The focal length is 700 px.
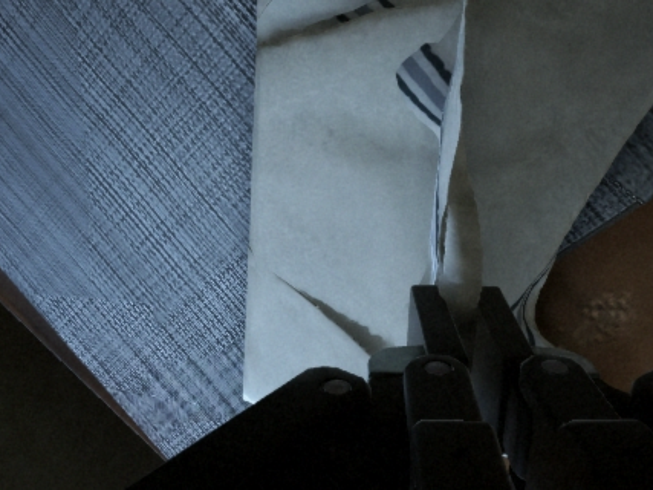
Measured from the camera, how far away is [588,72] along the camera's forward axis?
0.209m

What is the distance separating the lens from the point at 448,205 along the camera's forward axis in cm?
16.4

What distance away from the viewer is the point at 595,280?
23.7cm

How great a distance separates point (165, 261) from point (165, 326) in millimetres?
30

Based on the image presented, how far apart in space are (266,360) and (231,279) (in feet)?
0.119

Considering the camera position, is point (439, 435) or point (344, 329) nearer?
point (439, 435)

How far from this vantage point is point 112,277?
310mm

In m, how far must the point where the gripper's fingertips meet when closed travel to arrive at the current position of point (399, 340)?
0.092

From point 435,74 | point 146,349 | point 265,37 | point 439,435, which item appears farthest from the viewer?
point 146,349

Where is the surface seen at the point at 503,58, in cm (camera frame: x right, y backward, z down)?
(5.5, -21.6, -5.7)

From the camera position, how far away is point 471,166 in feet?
0.757

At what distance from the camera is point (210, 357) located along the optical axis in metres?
0.306

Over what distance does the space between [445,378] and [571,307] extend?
0.458 feet

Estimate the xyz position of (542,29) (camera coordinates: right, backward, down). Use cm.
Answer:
(6.5, -21.0, -6.5)

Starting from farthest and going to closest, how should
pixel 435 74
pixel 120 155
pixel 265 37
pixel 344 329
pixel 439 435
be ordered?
pixel 120 155 > pixel 344 329 > pixel 265 37 > pixel 435 74 > pixel 439 435

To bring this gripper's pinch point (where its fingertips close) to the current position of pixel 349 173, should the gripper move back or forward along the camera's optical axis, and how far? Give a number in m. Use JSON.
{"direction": "forward", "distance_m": 0.076}

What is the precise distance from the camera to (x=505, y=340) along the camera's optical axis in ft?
0.456

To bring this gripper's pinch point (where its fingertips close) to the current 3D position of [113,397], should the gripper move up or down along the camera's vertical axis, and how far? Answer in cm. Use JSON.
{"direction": "down", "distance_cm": 5.2}

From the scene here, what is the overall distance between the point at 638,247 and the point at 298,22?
0.136m

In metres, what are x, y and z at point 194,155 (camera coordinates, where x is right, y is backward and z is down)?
(-0.052, -0.278, -0.035)

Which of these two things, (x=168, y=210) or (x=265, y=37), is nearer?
(x=265, y=37)

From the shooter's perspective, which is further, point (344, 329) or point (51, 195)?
point (51, 195)

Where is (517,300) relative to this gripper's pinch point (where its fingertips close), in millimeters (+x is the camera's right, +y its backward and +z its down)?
(35, -70, 0)

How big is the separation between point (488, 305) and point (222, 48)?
0.154 metres

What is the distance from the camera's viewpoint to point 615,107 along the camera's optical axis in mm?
209

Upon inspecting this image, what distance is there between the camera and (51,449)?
1.310 feet
